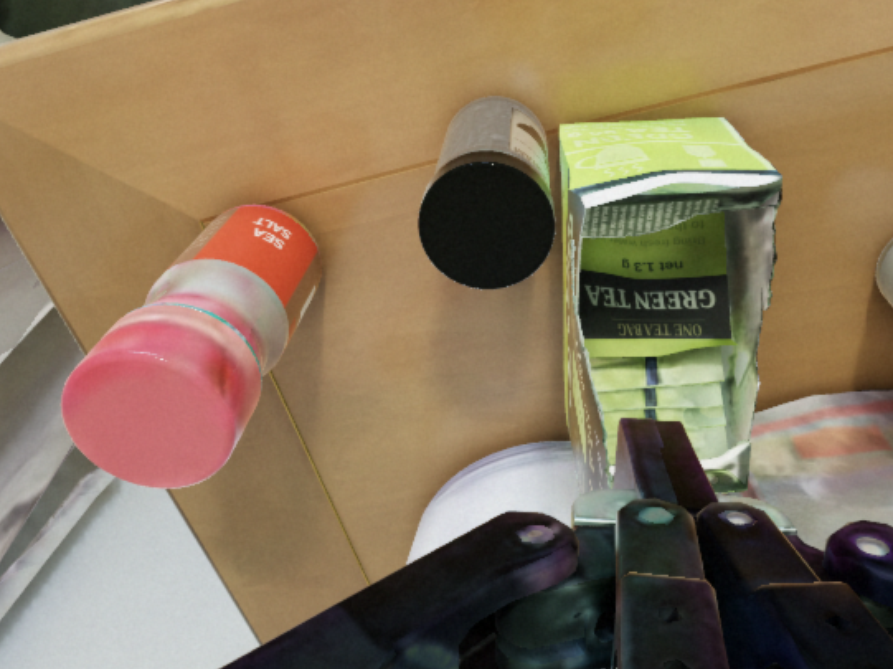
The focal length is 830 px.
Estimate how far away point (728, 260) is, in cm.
35.4
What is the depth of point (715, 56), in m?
0.34
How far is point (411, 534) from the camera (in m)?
0.46
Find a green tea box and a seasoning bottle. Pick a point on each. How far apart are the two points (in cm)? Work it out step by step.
Green tea box: at (672, 263), depth: about 33.8 cm
Seasoning bottle: at (233, 260), depth: about 31.1 cm
Offset in the image plane: about 16.8 cm
Depth offset = 33.8 - 31.1 = 2.7 cm
Straight-line distance = sqrt(offset in the image plane^2 + depth offset^2) = sqrt(16.8^2 + 2.7^2) = 17.0 cm
